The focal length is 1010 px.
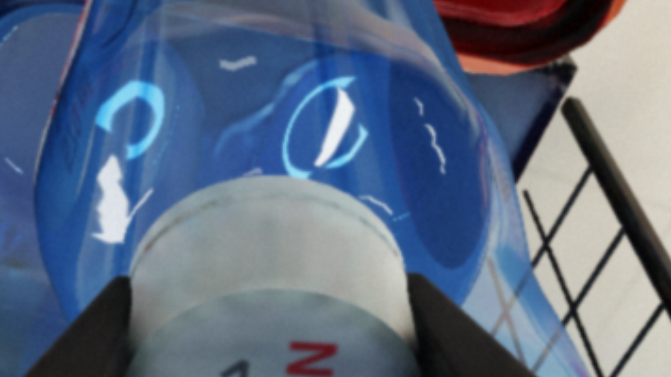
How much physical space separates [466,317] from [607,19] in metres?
0.30

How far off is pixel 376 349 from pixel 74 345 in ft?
0.09

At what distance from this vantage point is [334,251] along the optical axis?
100mm

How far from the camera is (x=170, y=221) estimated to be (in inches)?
4.23

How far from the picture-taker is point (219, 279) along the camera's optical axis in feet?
0.31

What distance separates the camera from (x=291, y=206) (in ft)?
0.34

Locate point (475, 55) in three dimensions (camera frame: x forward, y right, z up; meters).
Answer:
(0.381, 0.052, 0.050)

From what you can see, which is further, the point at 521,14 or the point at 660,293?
the point at 660,293

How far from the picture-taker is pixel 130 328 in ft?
0.33

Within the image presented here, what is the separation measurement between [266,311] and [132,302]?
18mm

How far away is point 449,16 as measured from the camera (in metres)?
0.37

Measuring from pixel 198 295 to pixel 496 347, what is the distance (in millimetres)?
28

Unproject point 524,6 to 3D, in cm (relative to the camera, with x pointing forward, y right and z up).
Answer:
(37.9, 7.0, 6.8)

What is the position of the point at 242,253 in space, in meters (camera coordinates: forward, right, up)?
(0.097, -0.009, -0.006)

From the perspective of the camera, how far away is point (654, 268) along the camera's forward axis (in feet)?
1.45

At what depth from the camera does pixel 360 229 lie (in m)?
0.11

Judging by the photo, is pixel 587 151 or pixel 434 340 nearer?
pixel 434 340

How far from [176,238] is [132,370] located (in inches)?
0.57

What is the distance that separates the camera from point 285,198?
4.14 inches

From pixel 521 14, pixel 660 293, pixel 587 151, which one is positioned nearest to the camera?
pixel 521 14

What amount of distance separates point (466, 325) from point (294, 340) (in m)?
0.02

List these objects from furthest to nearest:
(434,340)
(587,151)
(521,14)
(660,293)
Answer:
(587,151) → (660,293) → (521,14) → (434,340)
